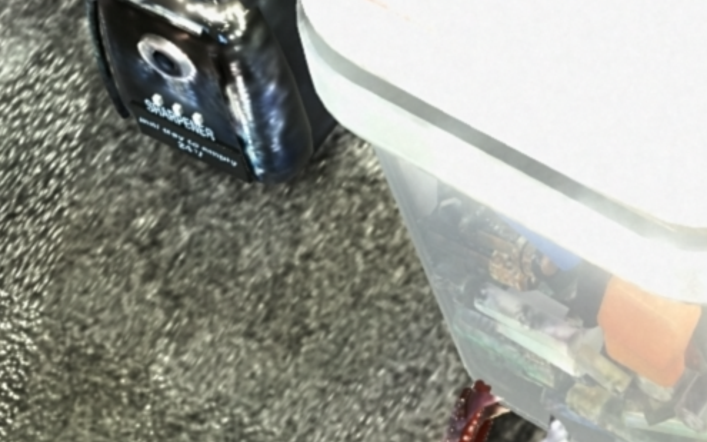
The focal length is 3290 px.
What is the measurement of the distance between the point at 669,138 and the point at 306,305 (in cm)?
29.7

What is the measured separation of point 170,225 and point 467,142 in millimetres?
289

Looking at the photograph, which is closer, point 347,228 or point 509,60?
point 509,60

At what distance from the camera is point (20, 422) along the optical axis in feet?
3.995

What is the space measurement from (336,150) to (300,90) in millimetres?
44

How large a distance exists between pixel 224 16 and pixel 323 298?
0.118 metres

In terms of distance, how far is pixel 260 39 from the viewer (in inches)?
46.59

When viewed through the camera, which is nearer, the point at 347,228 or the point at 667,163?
the point at 667,163

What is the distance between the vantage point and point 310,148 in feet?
4.091

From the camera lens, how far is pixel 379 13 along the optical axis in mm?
981

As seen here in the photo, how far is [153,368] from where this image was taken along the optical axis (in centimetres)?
122.1

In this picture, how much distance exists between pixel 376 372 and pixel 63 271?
131 mm

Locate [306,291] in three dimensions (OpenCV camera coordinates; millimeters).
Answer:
(-18, 26, 1229)

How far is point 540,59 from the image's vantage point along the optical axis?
0.977 metres

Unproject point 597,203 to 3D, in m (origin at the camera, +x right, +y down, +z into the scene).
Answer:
(0.072, -0.005, 0.966)

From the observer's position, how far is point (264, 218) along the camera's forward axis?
1.248 m

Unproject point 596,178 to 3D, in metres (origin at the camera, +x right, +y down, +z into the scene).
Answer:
(0.071, -0.012, 0.956)

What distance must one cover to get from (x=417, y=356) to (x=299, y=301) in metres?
0.052

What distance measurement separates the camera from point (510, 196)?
0.988 metres

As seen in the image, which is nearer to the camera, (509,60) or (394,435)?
(509,60)

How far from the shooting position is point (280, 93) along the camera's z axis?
47.54 inches
